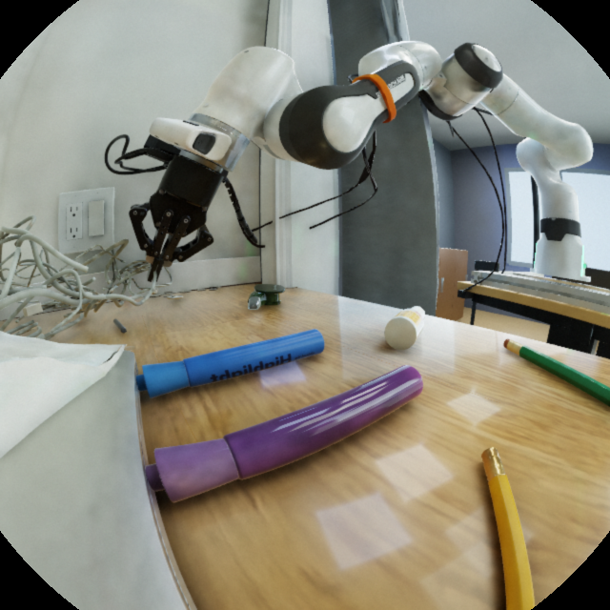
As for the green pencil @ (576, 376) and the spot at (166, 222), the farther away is the spot at (166, 222).
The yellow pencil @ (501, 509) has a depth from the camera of four centimetres.
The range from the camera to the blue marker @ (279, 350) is sixteen centimetres.
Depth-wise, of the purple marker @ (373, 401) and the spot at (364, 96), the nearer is the purple marker @ (373, 401).
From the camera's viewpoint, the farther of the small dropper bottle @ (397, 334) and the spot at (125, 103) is the spot at (125, 103).
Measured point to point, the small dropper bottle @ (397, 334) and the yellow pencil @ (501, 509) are fifteen centimetres apart.
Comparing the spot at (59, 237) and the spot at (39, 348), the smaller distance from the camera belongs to the spot at (39, 348).
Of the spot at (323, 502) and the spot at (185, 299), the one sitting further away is the spot at (185, 299).
